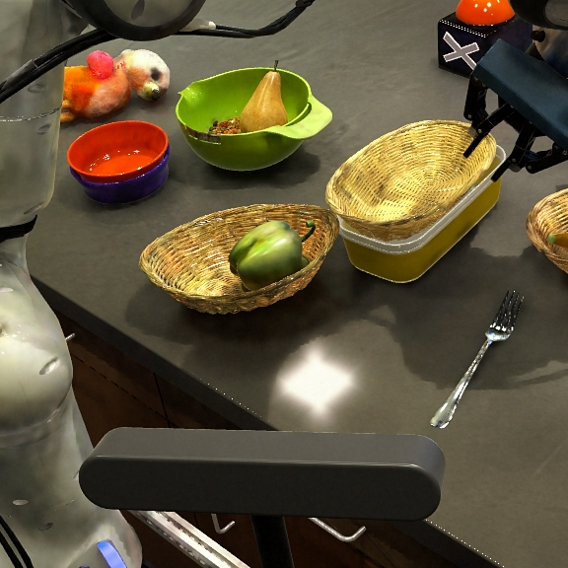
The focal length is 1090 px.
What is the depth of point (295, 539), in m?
1.274
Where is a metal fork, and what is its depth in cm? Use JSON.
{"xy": [438, 420], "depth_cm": 109.0}
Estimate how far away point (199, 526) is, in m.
1.484
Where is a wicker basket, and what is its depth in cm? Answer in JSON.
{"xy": [397, 161], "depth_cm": 134.6}
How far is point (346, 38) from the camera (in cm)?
179.6
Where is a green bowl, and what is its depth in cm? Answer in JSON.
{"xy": [202, 110], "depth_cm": 155.5}
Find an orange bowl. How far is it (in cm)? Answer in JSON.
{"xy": [126, 141], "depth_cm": 154.7}
